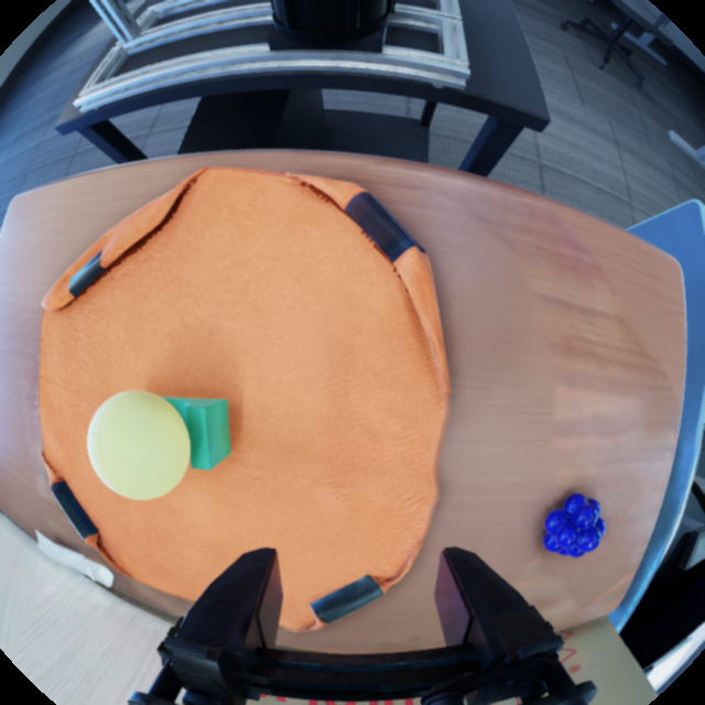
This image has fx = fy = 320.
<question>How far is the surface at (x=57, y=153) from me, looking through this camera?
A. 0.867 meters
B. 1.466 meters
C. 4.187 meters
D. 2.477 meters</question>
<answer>A</answer>
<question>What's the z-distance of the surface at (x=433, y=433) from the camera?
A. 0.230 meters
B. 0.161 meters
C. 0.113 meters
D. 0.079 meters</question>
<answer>B</answer>
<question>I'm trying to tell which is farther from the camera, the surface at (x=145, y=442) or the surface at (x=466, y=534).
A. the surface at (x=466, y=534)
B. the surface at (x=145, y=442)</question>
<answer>A</answer>
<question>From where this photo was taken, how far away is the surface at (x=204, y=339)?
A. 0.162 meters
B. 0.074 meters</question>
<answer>A</answer>
